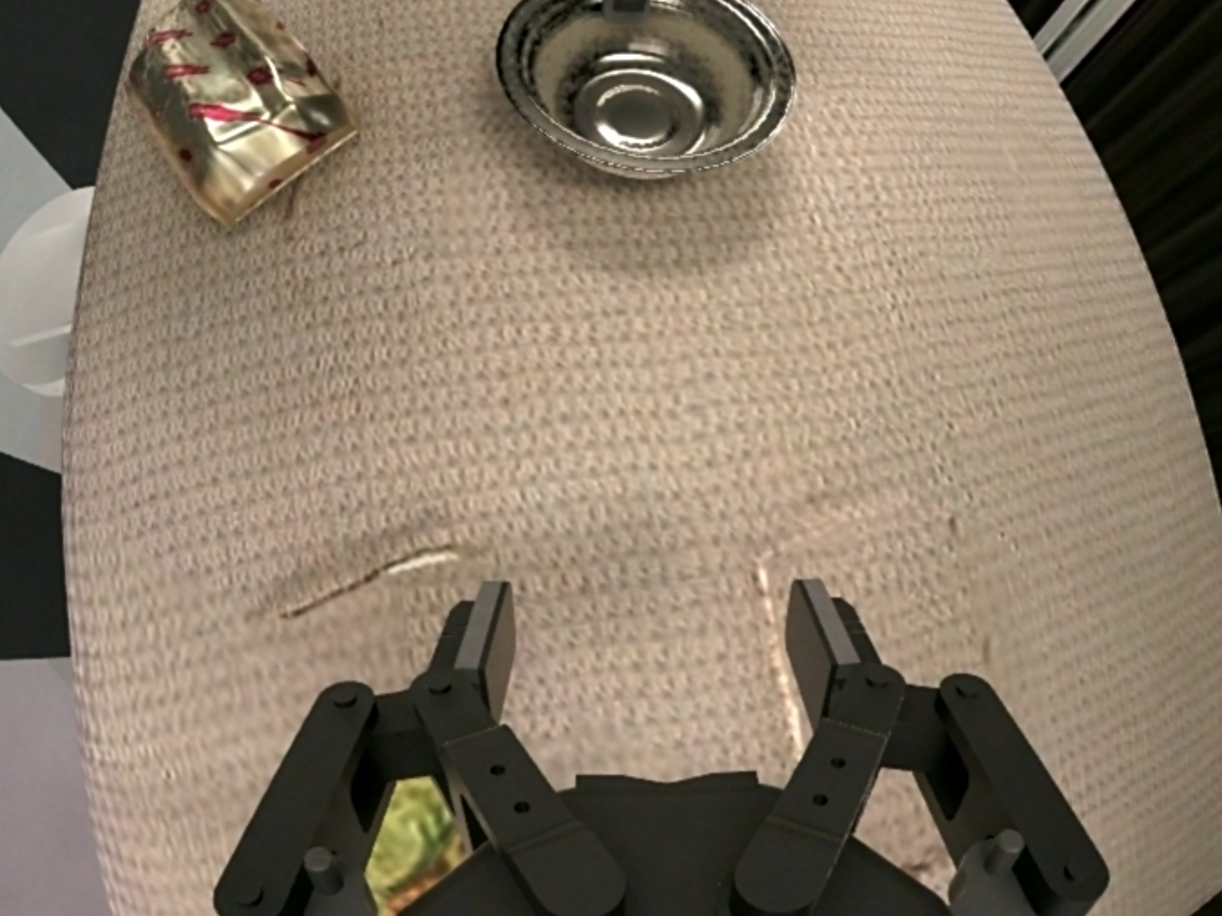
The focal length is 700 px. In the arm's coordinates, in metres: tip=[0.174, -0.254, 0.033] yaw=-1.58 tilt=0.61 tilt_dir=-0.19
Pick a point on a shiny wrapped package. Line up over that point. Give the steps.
Shiny wrapped package: pixel (274, 105)
Where the gripper would land: (610, 608)
Error right in the image ≈ -0.155 m
Error up in the image ≈ 0.201 m
Image right, in the arm's axes = (cos(yaw), sin(yaw)) = (cos(-1.58), sin(-1.58)) = (-0.009, -1.000)
Image up, in the arm's axes = (-sin(yaw), cos(yaw)) = (1.000, -0.009)
Move = error right × image right + error up × image up = -0.155 × (-0.009, -1.000) + 0.201 × (1.000, -0.009) = (0.202, 0.153) m
New position = tip + move = (0.174, -0.254) + (0.202, 0.153) = (0.376, -0.101) m
Distance to move = √(0.202² + 0.153²) = 0.253 m
Already lined up (within 0.02 m)? 0.253 ≥ 0.02, so no
